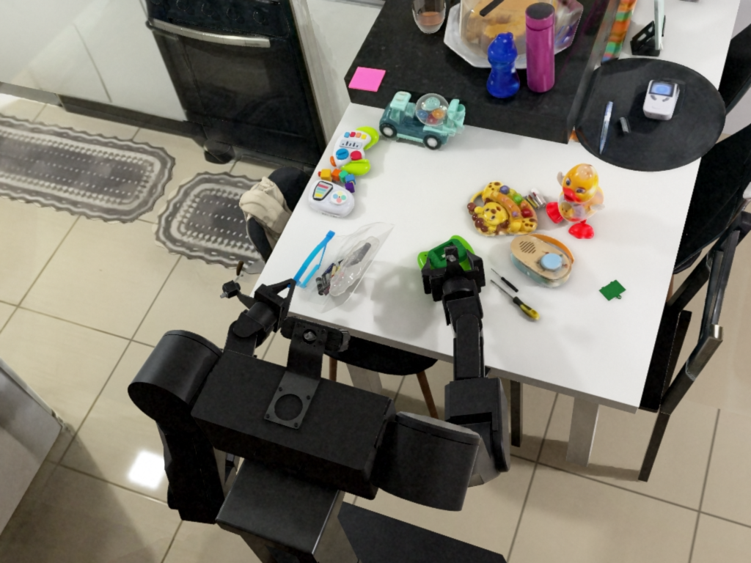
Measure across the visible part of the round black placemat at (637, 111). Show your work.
Actual span ≈ 33.1 cm
Edge pixels: (585, 94), (718, 138)
Span in the image = √((718 − 585)² + (138 − 94)²) = 140 px
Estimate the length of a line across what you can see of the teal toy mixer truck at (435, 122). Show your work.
Actual span ≈ 20.0 cm
Edge pixels: (384, 110), (464, 129)
Span in the image = √((464 − 384)² + (129 − 110)²) = 82 px
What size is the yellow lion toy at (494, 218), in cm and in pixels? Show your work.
Actual span ≈ 12.9 cm
Edge pixels: (478, 231), (522, 198)
Span in the image = √((522 − 478)² + (231 − 198)²) = 55 px
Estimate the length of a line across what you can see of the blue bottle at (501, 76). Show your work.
Actual span ≈ 7.1 cm
Edge pixels: (489, 76), (519, 77)
Span in the image = √((519 − 489)² + (77 − 76)²) = 30 px
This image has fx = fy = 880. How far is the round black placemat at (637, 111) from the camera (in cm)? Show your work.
Distance = focal length × actual span ÷ span in the image = 880 × 33.1 ÷ 140 = 208.1 cm
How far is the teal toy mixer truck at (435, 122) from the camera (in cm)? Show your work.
Distance = focal length × actual span ÷ span in the image = 880 × 20.0 ÷ 82 = 214.6 cm
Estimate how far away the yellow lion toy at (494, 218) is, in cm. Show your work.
Distance = focal length × actual span ÷ span in the image = 880 × 12.9 ÷ 55 = 206.4 cm
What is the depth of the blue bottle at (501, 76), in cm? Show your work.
Distance = focal length × actual span ÷ span in the image = 880 × 7.1 ÷ 30 = 208.3 cm
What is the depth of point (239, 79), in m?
2.87
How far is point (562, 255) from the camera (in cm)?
186.7
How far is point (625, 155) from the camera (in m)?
2.04
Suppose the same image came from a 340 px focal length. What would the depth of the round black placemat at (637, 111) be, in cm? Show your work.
Distance = focal length × actual span ÷ span in the image = 340 × 33.1 ÷ 140 = 80.4 cm
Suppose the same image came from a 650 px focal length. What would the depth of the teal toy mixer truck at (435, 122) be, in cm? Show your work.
Distance = focal length × actual span ÷ span in the image = 650 × 20.0 ÷ 82 = 158.5 cm
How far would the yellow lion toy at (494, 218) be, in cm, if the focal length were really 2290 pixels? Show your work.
Distance = focal length × actual span ÷ span in the image = 2290 × 12.9 ÷ 55 = 537.1 cm
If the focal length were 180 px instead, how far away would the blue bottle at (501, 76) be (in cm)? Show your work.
Distance = focal length × actual span ÷ span in the image = 180 × 7.1 ÷ 30 = 42.6 cm
